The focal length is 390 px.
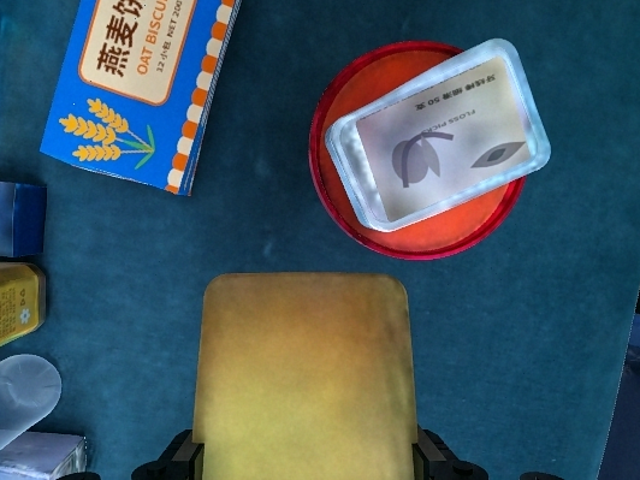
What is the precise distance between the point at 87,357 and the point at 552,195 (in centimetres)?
41.6

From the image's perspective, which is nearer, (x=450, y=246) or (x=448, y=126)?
(x=448, y=126)

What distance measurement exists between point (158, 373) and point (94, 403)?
59mm

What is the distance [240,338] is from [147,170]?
18.3 cm

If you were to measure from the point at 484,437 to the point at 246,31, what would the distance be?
15.75 inches

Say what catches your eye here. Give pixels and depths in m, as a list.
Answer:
- dark blue box [12, 226]: 0.266 m
- blue cookie box [149, 76]: 0.256 m

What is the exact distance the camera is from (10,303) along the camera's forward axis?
0.26 m

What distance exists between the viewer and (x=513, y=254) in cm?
34.1

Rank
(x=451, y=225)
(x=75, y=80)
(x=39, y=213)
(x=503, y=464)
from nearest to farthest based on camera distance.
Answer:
1. (x=451, y=225)
2. (x=75, y=80)
3. (x=39, y=213)
4. (x=503, y=464)

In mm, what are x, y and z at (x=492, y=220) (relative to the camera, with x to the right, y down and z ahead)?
(94, -10, 216)

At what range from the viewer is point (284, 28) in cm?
30.8

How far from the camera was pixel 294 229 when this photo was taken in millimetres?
321

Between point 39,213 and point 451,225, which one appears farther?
point 39,213

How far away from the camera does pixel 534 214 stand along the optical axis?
1.115 feet

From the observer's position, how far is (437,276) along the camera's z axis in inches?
13.23

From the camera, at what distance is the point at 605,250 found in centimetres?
34.8

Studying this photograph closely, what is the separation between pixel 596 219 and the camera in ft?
1.13

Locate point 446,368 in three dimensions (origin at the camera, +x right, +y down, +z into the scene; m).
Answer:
(0.110, 0.112, 0.343)
